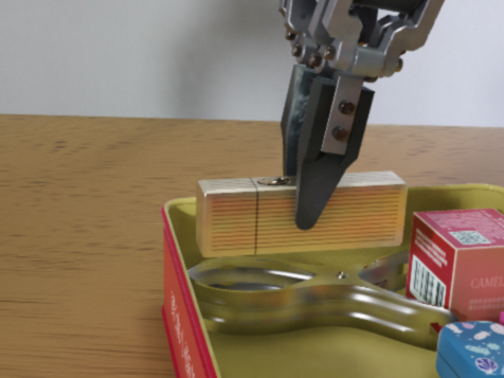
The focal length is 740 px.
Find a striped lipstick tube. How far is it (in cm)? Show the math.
Location: (230, 227)
Edges: (195, 219), (405, 209)
Size in the image = √((405 - 195)² + (219 - 209)²) = 210 px
True size ≈ 8.5 cm
Distance = focal length × true size / size in the image = 740 × 8.5 / 210 = 30.0 cm
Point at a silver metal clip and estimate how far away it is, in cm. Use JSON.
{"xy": [351, 298], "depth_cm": 34.0}
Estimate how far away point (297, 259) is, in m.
0.376
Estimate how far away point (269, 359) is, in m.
0.321
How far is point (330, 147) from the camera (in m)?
0.273
